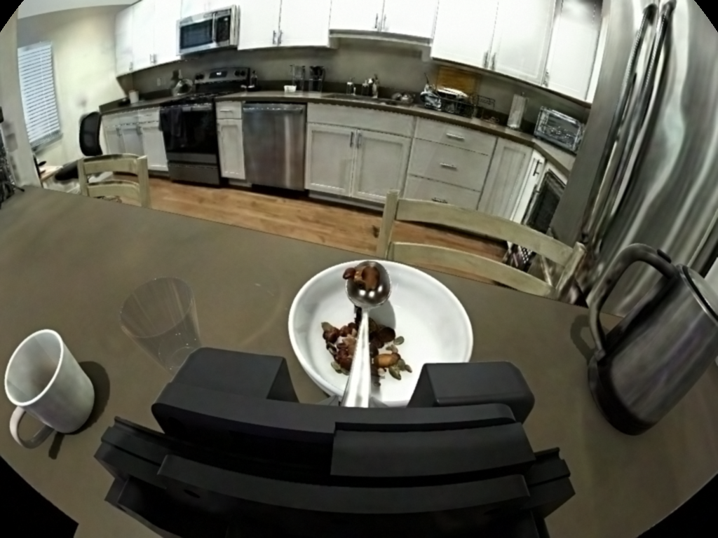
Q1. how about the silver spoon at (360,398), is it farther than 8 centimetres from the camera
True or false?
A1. true

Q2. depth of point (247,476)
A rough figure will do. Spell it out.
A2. three centimetres

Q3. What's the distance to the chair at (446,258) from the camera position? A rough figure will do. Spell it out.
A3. sixty-five centimetres

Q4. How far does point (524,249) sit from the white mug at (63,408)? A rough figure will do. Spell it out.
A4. one hundred eighty-nine centimetres

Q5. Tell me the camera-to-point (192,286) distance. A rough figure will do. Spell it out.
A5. thirty-five centimetres

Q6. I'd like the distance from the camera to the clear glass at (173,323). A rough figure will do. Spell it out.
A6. twenty-six centimetres

